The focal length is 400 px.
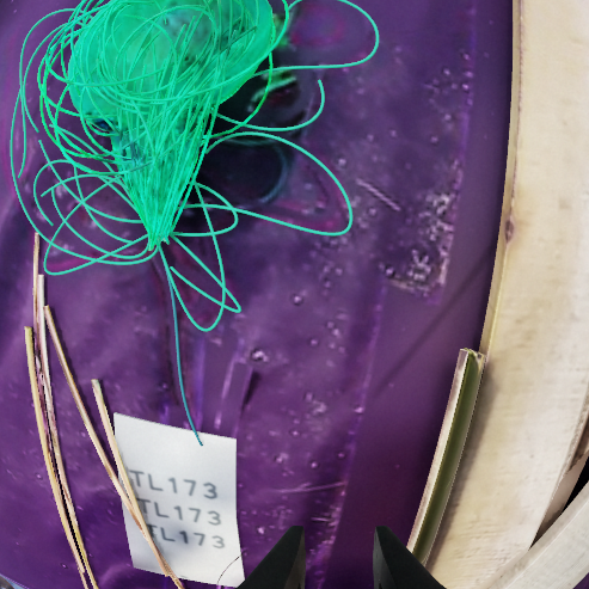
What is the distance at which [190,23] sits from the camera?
13.2cm

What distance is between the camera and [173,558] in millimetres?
210

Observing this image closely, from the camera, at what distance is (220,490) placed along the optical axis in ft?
0.648

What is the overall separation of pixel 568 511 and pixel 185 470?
0.694 ft

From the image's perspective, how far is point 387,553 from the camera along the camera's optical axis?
2.71 inches

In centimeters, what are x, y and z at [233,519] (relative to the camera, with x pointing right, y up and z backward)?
(-3.6, -12.5, -20.0)

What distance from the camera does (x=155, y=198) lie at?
15.0 cm

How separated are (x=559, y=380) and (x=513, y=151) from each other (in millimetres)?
108

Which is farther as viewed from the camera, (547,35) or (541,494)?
(541,494)

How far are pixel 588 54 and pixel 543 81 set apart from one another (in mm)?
38

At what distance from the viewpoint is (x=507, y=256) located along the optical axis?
150 millimetres

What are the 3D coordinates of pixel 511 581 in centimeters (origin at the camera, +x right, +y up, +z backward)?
(11.7, -16.8, -16.7)

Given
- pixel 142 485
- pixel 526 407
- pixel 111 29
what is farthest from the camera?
pixel 142 485

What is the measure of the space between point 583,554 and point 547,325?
16.4cm

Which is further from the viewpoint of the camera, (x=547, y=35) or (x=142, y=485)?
(x=142, y=485)

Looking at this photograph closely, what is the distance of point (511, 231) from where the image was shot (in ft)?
0.486

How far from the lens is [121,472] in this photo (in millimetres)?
196
